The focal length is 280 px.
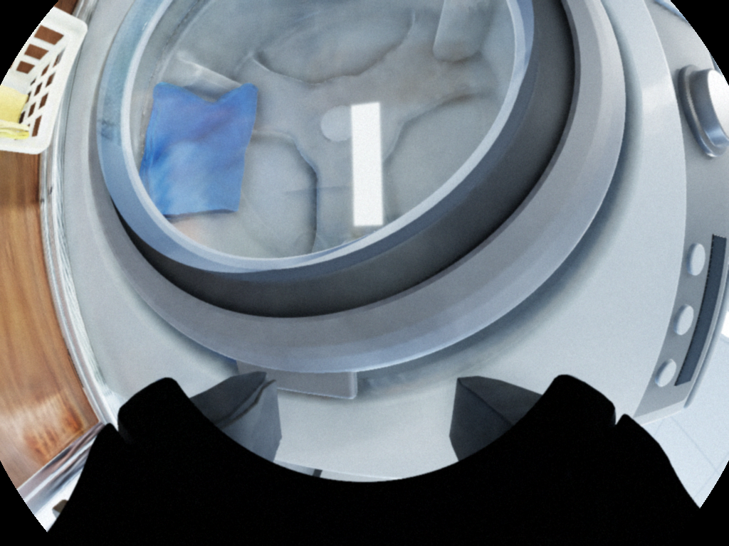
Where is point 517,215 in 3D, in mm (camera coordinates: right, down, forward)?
(39, -15, 64)

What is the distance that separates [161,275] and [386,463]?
0.403ft

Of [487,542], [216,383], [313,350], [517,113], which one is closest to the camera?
[487,542]

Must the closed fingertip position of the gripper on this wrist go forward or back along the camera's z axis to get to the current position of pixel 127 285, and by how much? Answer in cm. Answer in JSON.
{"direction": "forward", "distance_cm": 3.6}

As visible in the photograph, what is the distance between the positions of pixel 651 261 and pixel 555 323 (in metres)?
0.049

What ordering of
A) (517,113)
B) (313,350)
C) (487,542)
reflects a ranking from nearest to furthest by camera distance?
(487,542), (517,113), (313,350)

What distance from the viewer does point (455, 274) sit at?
0.071 metres

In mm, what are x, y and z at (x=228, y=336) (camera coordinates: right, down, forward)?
(-48, 22, 90)

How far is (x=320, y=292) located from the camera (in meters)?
0.083

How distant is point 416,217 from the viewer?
0.252 feet

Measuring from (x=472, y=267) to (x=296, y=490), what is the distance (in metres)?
0.066

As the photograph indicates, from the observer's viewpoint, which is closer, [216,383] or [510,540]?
[510,540]

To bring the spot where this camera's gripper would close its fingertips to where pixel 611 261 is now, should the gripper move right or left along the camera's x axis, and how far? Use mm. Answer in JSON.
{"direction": "right", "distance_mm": 83}

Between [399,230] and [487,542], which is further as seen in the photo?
[399,230]

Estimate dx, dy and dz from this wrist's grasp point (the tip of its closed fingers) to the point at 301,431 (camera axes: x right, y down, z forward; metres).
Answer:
(-0.028, 0.031, 0.031)

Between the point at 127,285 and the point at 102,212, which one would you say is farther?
the point at 127,285

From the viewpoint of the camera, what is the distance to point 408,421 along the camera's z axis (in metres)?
0.096

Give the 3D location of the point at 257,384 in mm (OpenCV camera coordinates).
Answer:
(-26, 27, 62)

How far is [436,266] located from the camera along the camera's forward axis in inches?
2.96

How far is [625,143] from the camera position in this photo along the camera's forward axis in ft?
0.199

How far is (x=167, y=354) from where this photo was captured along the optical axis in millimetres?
113

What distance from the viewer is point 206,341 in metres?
0.095

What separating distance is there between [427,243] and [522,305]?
4.5 cm

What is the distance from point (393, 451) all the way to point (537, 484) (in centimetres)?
10.6

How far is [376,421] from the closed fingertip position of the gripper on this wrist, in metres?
0.030

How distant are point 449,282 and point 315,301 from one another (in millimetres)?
40

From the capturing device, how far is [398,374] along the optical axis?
99 mm
